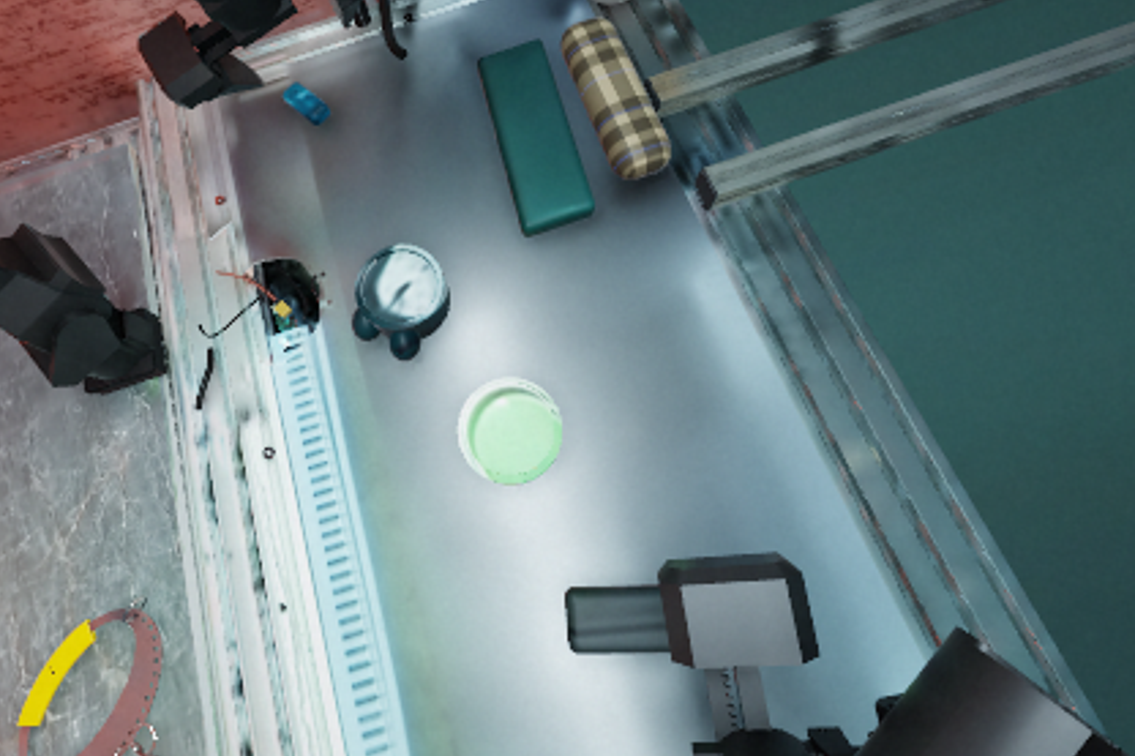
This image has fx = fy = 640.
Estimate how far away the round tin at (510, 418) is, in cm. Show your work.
Actual span ≈ 8.4 cm
Opposite edges: (510, 377), (510, 485)
Span in the image = 485 − 377 = 108 px
Distance = focal length × actual span ÷ span in the image = 640 × 8.4 ÷ 108 = 49.8 cm
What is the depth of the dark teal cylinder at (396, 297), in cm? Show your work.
Actual span ≈ 8.2 cm
Opposite edges: (357, 276), (442, 321)
Span in the image = √((442 − 357)² + (321 − 276)²) = 96 px
Distance = focal length × actual span ÷ span in the image = 640 × 8.2 ÷ 96 = 54.7 cm
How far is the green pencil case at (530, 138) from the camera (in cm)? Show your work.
Actual span ≈ 6.9 cm
Opposite edges: (499, 149), (569, 126)
Span in the image = √((569 − 499)² + (149 − 126)²) = 74 px
Distance = focal length × actual span ÷ span in the image = 640 × 6.9 ÷ 74 = 59.7 cm
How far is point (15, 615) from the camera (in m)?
0.528
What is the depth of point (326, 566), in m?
0.511
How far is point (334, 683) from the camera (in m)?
0.481
